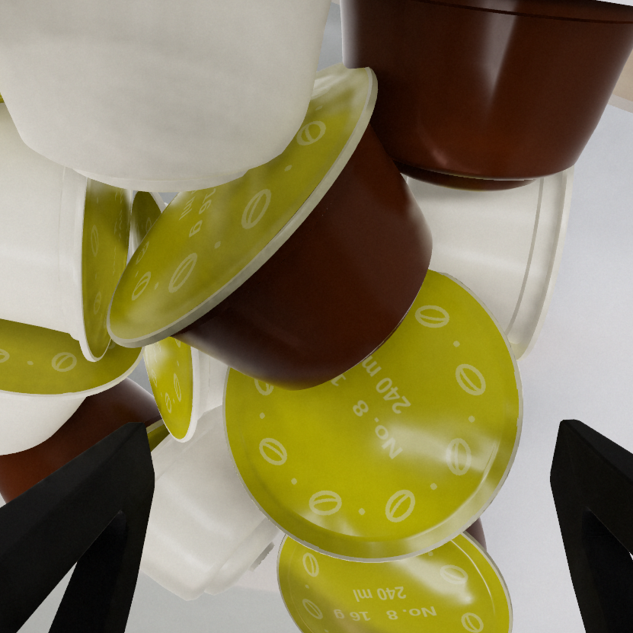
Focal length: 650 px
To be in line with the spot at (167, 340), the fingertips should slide 3.7 centimeters to the left.
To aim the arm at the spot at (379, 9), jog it 0.3 centimeters to the right and 7.0 centimeters up.
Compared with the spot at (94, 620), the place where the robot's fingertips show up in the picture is higher.
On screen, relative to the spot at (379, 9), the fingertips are lower.
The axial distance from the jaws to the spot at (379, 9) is 0.9 centimeters.
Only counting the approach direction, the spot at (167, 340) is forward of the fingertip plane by 2.5 centimeters.
